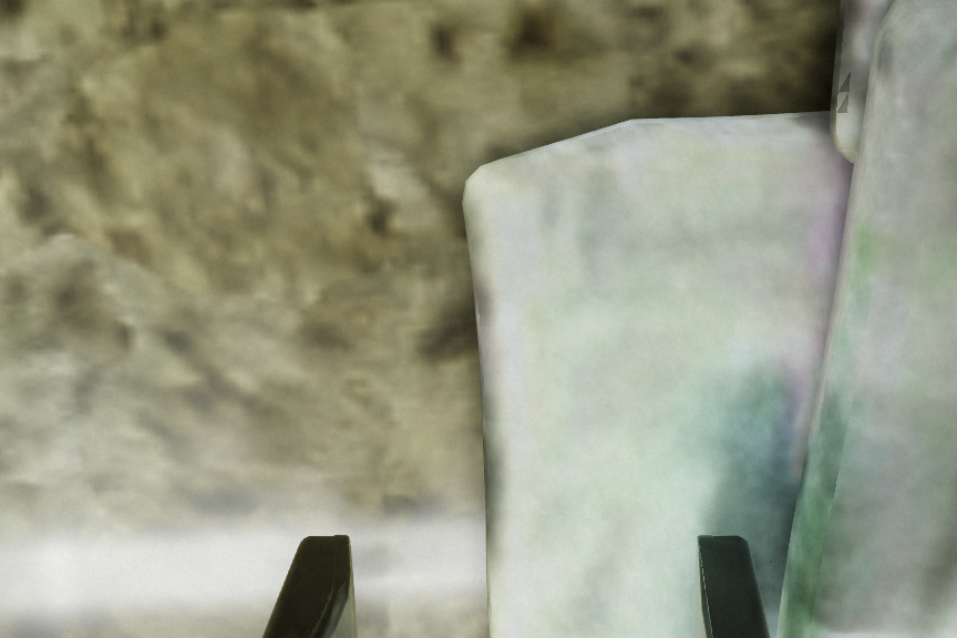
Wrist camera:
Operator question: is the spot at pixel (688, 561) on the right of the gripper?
Yes.

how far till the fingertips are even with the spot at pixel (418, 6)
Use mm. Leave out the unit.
11

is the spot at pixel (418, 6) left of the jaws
Yes.

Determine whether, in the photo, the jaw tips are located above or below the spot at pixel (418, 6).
Below.

